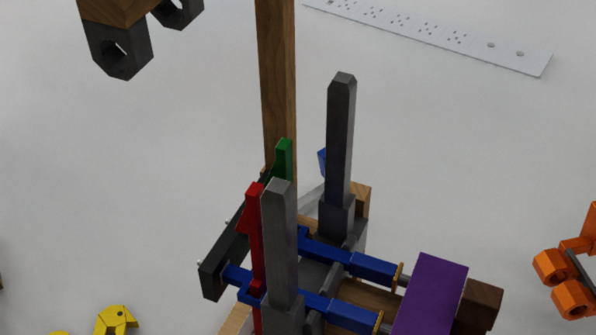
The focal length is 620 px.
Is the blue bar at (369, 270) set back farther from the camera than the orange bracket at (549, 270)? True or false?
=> false
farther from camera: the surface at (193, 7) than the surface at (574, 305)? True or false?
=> false
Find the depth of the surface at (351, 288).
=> about 310 mm
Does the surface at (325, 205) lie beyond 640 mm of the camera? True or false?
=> false
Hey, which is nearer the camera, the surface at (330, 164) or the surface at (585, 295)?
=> the surface at (330, 164)
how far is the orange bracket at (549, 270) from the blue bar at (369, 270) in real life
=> about 171 mm
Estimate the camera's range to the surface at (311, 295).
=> about 291 mm
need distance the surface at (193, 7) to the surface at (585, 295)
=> about 304 mm
